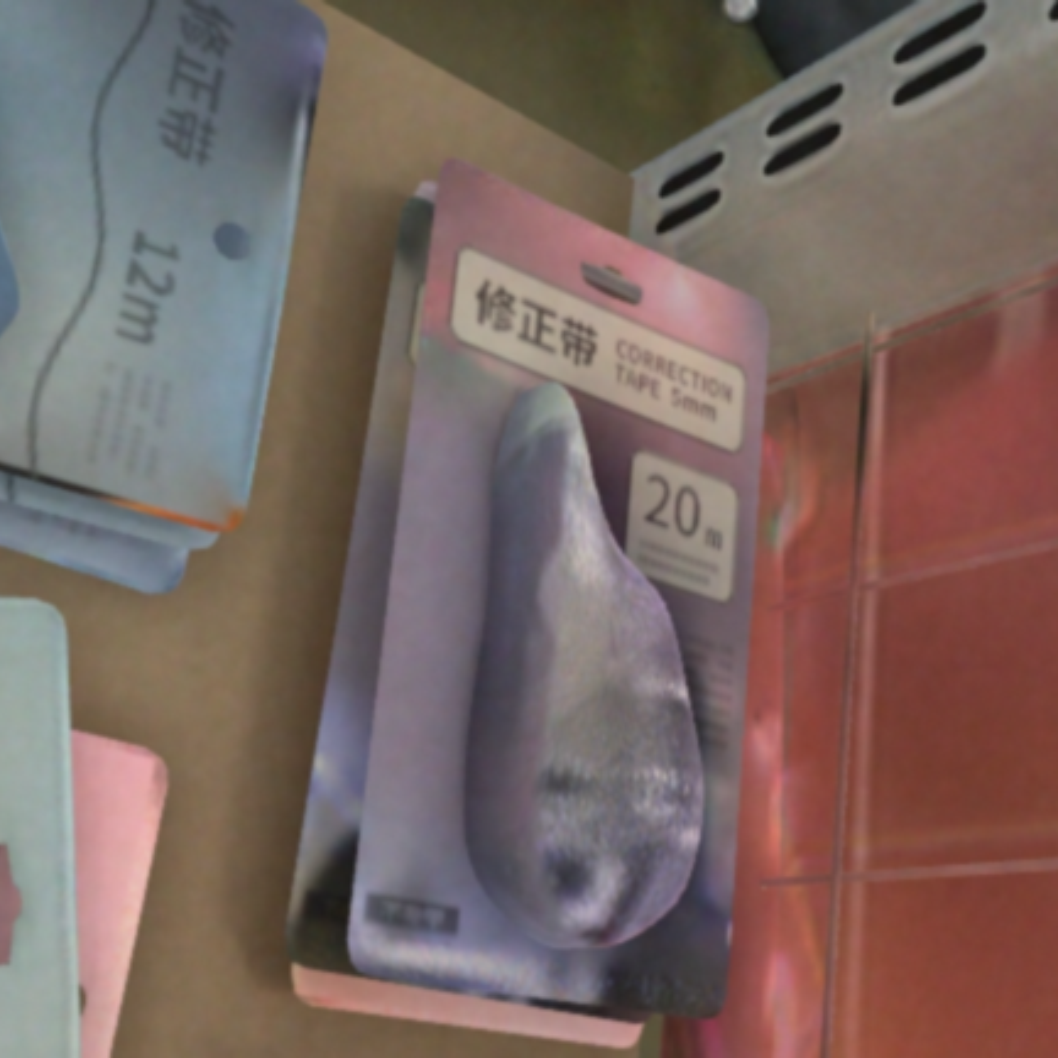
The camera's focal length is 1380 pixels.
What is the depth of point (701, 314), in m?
0.29
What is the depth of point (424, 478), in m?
0.24
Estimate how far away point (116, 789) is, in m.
0.22
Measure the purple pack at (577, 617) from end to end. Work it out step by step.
True size ≈ 14.9 cm
Edge pixels: (533, 996), (623, 238)
Apparent size = √((623 - 533)² + (996 - 238)²) = 763 px
